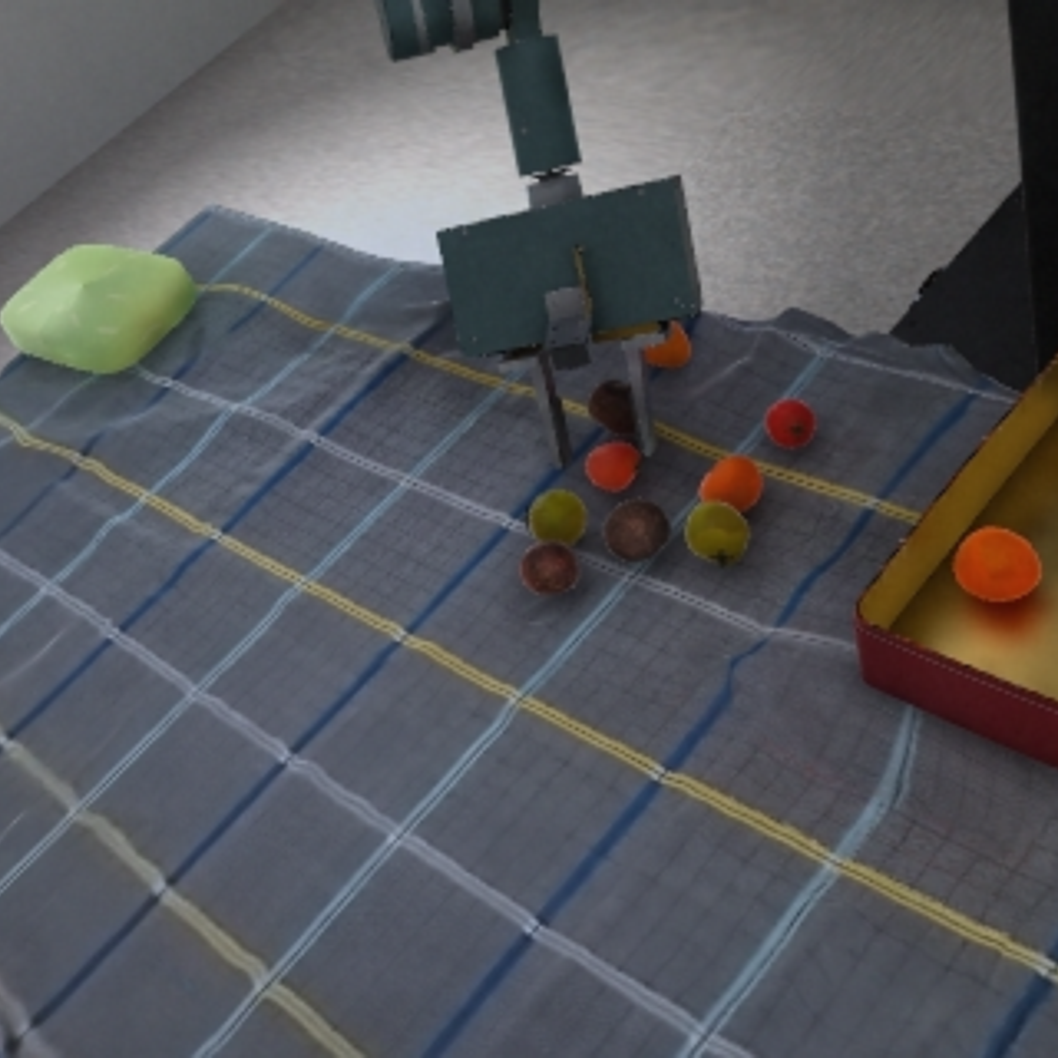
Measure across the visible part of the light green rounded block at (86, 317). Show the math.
True size ≈ 14.6 cm
Edges: (44, 360), (151, 253)
Apparent size = √((151 − 44)² + (360 − 253)²) = 151 px
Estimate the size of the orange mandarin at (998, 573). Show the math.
True size ≈ 3.8 cm
Edges: (998, 529), (998, 600)
Apparent size = 600 − 529 = 71 px
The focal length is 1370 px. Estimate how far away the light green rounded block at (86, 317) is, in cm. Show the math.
Distance from the camera = focal length × true size / apparent size = 1370 × 14.6 / 151 = 132.5 cm
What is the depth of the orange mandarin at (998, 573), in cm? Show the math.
Distance from the camera = focal length × true size / apparent size = 1370 × 3.8 / 71 = 73.3 cm
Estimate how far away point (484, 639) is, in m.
0.869
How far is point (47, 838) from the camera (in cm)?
89.5
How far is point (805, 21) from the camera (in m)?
2.462
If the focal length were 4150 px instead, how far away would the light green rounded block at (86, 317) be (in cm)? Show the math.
Distance from the camera = focal length × true size / apparent size = 4150 × 14.6 / 151 = 401.3 cm
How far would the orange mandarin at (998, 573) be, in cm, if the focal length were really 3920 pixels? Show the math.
Distance from the camera = focal length × true size / apparent size = 3920 × 3.8 / 71 = 209.8 cm
